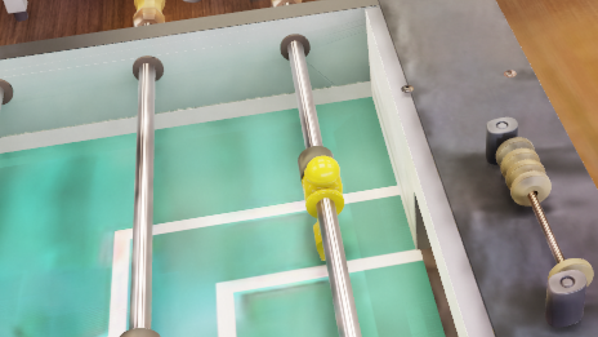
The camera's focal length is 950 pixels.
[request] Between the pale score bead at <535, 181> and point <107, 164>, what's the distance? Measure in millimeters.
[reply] 474 millimeters
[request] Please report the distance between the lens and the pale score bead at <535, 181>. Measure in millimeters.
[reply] 679 millimeters
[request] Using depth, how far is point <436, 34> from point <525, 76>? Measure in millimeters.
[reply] 107 millimeters
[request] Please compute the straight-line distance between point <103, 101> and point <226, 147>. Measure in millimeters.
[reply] 135 millimeters
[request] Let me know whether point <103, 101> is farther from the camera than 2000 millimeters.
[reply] no
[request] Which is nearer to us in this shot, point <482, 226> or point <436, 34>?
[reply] point <482, 226>
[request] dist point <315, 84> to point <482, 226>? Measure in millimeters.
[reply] 357 millimeters
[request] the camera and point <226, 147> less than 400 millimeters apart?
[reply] no
